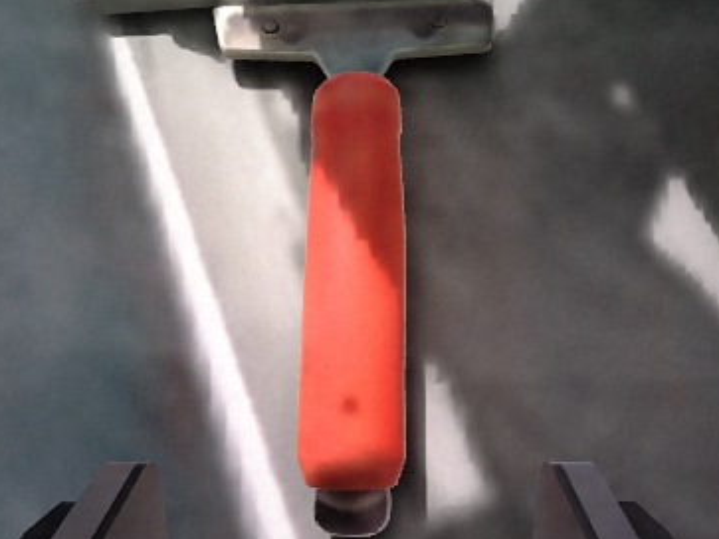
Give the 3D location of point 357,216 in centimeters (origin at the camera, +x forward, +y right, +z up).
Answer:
(14.9, -0.1, 1.6)

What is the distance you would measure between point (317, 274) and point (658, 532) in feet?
0.319

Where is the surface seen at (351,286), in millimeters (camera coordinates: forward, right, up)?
(144, -2, -4)

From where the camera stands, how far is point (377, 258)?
0.147m

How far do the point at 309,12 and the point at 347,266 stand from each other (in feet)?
0.333

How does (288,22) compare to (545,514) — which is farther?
(288,22)

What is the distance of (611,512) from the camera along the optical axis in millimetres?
72

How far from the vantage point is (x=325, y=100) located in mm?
162

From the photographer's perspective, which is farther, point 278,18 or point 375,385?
point 278,18

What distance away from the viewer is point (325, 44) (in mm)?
178

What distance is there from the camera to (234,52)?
18.2cm

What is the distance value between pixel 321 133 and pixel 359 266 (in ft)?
0.152

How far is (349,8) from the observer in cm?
18.1

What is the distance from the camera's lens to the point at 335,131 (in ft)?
0.517

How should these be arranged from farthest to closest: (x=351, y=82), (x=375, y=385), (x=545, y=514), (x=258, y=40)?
(x=258, y=40) > (x=351, y=82) > (x=375, y=385) > (x=545, y=514)

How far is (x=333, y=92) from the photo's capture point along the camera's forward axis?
0.161 meters

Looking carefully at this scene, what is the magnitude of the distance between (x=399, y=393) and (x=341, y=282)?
33 millimetres
